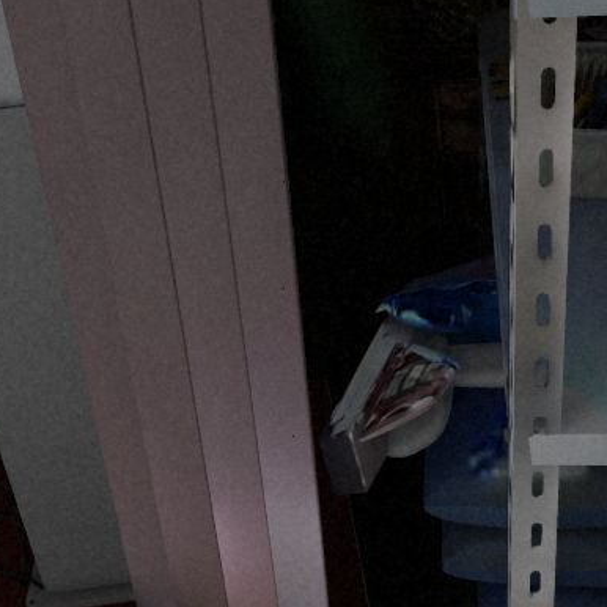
How far into the scene is the point at (46, 606), counting from the camera? Measure in cm. Return JSON.
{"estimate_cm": 108.6}

Estimate how far from the lens the point at (329, 213) is. Measure in cm. Return JSON.
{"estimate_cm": 260.6}

Tell me which of the point at (464, 546) and the point at (450, 577) is more distant from the lens. Return JSON.
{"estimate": "point at (450, 577)"}

From the camera, how far is the point at (453, 299)? Measure in cm. Return JSON.
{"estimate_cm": 95.7}

which is deeper the point at (19, 241) or the point at (430, 574)
Return JSON.
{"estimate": "point at (430, 574)"}

